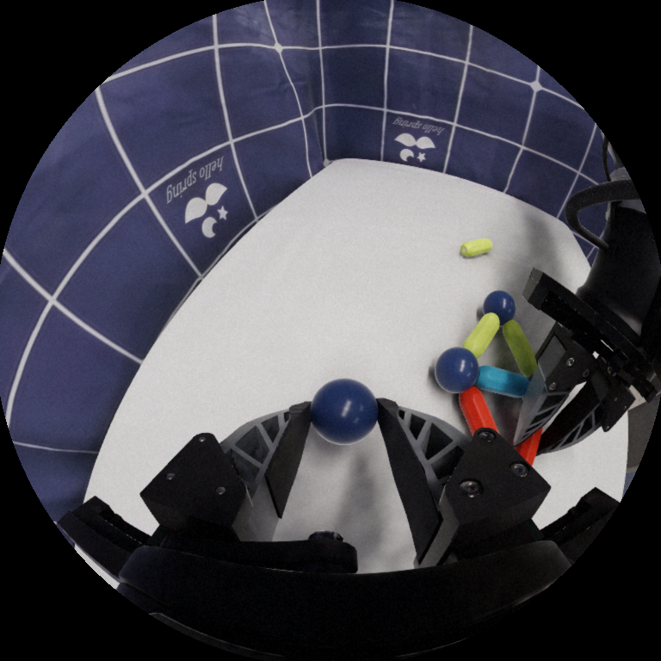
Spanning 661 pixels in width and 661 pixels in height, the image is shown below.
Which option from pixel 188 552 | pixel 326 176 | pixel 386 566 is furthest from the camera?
pixel 326 176

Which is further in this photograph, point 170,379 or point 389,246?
point 389,246

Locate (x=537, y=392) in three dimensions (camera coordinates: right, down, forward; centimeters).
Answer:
(12.8, 3.8, 10.0)

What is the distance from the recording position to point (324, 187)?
363 millimetres

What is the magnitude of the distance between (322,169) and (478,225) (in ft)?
1.102

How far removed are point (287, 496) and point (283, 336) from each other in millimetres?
149

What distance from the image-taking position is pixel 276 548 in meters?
0.022

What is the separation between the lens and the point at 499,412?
147mm

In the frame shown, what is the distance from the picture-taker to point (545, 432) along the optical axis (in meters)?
0.110

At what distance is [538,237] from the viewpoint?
26.6 centimetres

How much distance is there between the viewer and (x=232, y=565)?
0.011 metres

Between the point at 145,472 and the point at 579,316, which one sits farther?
the point at 145,472

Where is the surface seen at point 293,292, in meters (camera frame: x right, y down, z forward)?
(-0.037, -0.039, 0.230)

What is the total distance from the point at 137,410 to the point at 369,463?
0.230 meters

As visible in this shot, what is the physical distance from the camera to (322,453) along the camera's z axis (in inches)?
5.88

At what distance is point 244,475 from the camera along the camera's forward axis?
0.206 feet

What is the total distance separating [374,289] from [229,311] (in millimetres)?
150
